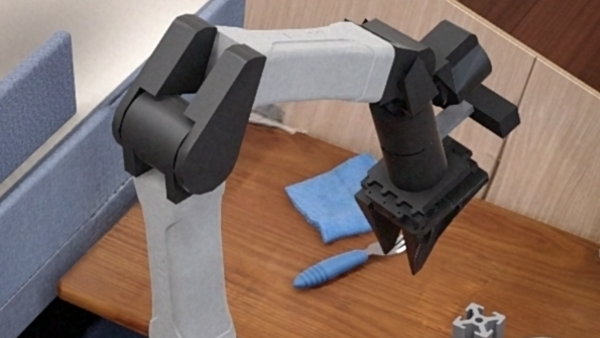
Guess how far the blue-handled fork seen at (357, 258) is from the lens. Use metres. 2.25
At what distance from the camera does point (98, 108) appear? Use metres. 2.32
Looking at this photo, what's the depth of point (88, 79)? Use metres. 2.37
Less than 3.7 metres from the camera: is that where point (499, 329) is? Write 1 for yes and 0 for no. 1
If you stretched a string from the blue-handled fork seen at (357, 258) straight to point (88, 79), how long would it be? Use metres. 0.37
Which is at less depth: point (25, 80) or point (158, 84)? point (158, 84)
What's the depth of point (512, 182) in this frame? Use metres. 2.32
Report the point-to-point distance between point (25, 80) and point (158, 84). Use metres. 0.45
